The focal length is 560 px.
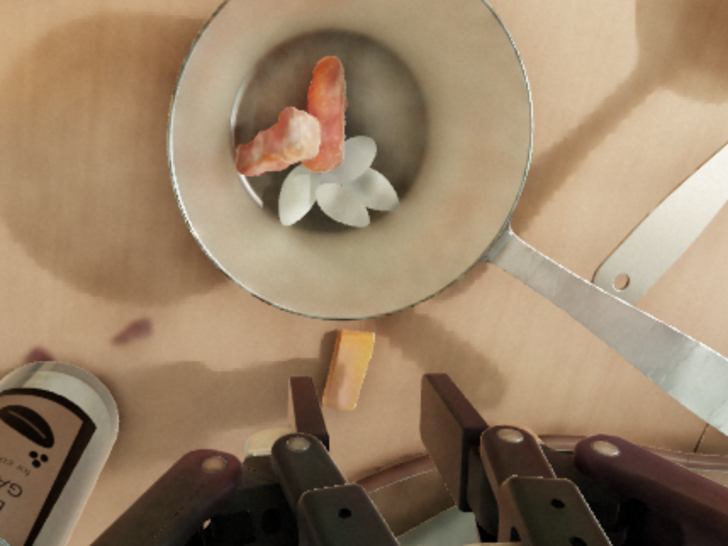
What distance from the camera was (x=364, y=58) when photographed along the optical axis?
0.161m

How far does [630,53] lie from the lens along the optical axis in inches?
7.00

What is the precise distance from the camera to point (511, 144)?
0.140m

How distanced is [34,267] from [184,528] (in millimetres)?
108

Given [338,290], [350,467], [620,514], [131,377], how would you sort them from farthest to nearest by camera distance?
1. [350,467]
2. [131,377]
3. [338,290]
4. [620,514]

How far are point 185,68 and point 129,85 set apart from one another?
47 millimetres

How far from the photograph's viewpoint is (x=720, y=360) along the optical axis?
0.162m

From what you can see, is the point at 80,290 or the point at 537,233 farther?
the point at 537,233

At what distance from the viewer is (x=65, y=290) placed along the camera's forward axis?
0.545 ft

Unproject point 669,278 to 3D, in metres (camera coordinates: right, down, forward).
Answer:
(0.104, 0.002, 0.206)

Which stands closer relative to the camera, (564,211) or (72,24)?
(72,24)

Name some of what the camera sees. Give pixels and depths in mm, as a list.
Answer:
- small measuring cup [688, 217]: 164 mm
- seed [360, 158]: 164 mm

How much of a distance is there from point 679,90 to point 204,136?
14.6 centimetres

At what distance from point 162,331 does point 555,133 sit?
13.9 cm

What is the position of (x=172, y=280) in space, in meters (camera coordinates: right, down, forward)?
(-0.061, 0.002, 0.172)

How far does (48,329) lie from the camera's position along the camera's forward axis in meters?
0.169

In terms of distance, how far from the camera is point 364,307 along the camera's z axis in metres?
0.144

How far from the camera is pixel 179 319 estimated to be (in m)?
0.176
